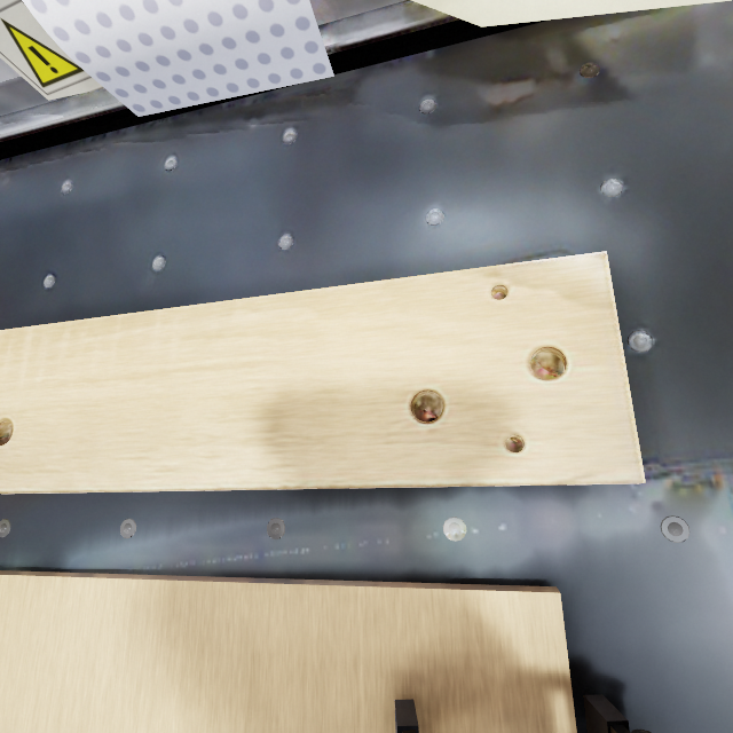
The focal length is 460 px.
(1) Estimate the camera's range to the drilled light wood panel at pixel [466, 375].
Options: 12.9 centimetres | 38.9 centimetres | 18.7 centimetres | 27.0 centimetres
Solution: 18.7 centimetres
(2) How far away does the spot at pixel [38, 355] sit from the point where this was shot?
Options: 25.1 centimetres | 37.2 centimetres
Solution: 25.1 centimetres
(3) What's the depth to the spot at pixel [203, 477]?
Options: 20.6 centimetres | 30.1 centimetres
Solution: 20.6 centimetres
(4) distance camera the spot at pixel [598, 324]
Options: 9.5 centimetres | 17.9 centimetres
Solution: 17.9 centimetres
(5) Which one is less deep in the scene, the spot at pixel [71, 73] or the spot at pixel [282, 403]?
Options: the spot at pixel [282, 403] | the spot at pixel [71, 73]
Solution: the spot at pixel [282, 403]
